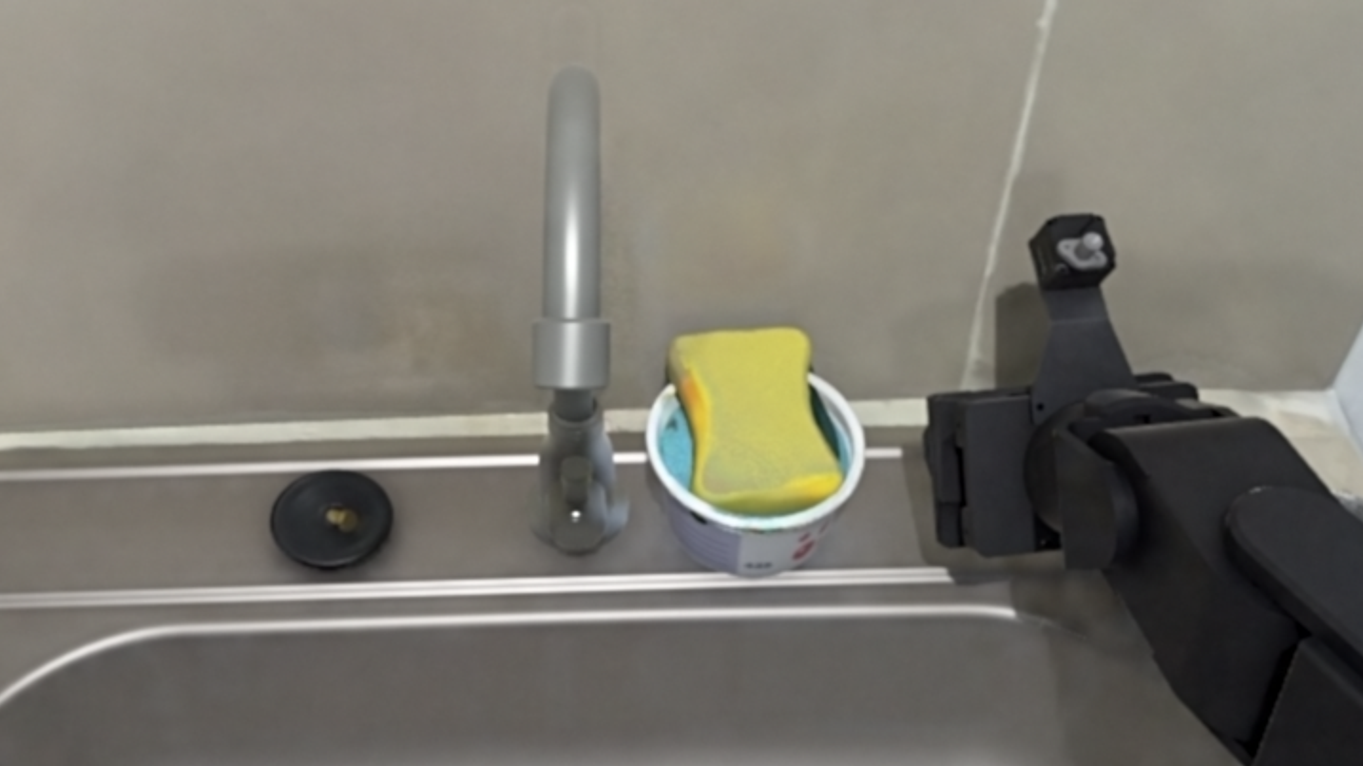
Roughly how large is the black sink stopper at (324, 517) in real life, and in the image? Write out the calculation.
Physical size ≈ 5.8 cm
Opposite edges: (269, 517), (393, 517)
Size in the image = 393 − 269 = 124 px
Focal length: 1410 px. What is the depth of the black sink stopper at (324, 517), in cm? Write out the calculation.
Distance from the camera = focal length × physical size / size in the image = 1410 × 5.8 / 124 = 66.0 cm
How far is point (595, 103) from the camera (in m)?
0.459
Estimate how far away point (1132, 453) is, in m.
0.489
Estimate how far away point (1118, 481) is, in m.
0.491
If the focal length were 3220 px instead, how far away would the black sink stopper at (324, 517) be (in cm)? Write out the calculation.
Distance from the camera = focal length × physical size / size in the image = 3220 × 5.8 / 124 = 150.6 cm
